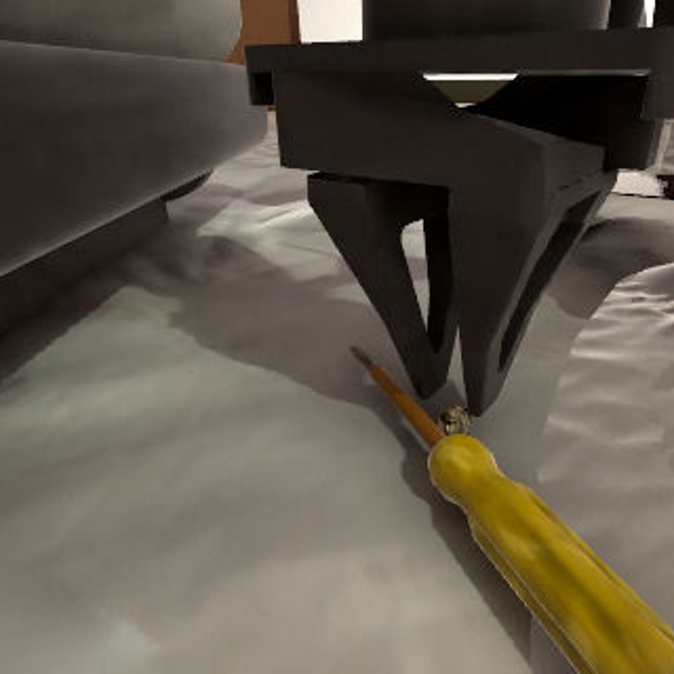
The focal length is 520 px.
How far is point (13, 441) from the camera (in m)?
0.17
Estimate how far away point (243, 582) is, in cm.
12.0
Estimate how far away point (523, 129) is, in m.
0.10
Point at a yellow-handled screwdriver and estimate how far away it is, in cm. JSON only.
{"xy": [599, 626], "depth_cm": 9.3}
